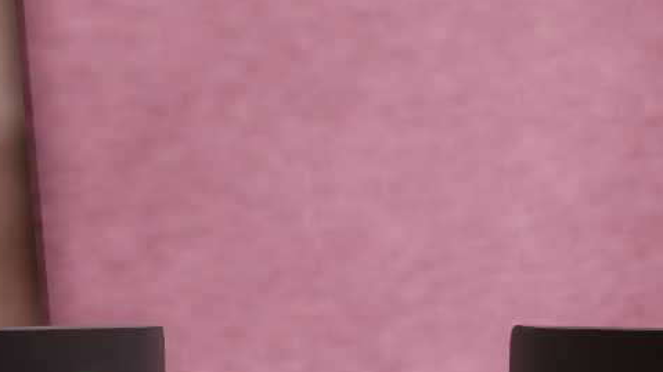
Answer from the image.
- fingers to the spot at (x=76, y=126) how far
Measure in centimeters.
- roughly 5.8 centimetres
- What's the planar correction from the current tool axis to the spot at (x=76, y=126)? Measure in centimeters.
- 3.4 centimetres left, then 1.5 centimetres up
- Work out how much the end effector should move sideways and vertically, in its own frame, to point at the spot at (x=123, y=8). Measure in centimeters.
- 2.8 centimetres left, then 3.1 centimetres up
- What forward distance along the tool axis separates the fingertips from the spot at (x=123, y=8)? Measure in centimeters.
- roughly 4.5 centimetres
